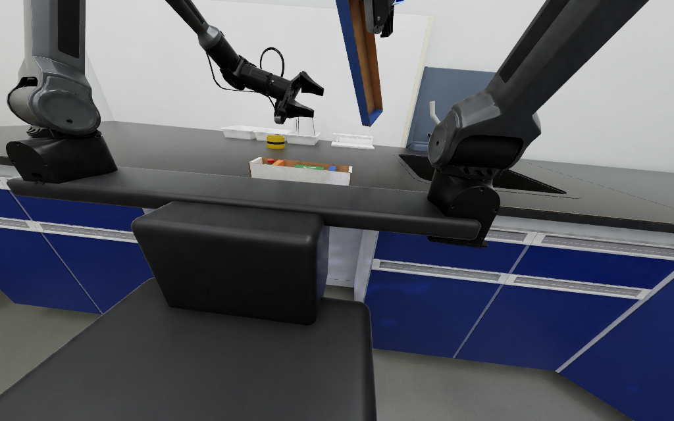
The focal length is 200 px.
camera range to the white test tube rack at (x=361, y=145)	1147 mm
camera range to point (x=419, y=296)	724 mm
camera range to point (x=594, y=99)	1055 mm
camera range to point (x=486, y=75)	1034 mm
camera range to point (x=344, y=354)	236 mm
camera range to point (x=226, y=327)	259 mm
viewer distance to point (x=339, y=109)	1168 mm
